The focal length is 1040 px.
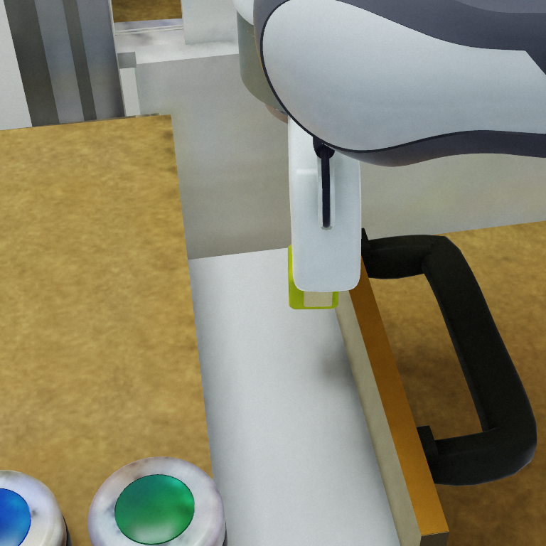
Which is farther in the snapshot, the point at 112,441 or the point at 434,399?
the point at 434,399

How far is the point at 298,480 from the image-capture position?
71.0 cm

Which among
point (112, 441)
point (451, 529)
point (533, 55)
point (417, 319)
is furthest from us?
point (417, 319)

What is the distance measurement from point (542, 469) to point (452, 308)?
0.603 ft

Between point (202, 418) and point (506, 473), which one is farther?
point (506, 473)

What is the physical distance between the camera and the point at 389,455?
671 mm

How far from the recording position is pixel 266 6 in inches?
15.79

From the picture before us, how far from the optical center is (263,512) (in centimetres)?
69.2

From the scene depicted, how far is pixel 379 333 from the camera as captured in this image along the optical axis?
2.361ft

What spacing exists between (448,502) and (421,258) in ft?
0.646

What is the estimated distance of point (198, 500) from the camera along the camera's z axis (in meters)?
0.529

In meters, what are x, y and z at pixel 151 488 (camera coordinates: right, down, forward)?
(-0.062, 0.110, 0.532)

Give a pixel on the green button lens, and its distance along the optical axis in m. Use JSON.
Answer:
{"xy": [156, 513], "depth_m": 0.521}

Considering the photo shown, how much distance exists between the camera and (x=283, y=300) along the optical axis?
2.724ft

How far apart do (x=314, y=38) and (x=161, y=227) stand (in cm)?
35.5

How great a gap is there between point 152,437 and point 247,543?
0.399ft

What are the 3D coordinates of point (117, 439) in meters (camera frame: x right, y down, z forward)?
(-0.089, 0.096, 0.601)

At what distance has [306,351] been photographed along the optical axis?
79.2 centimetres
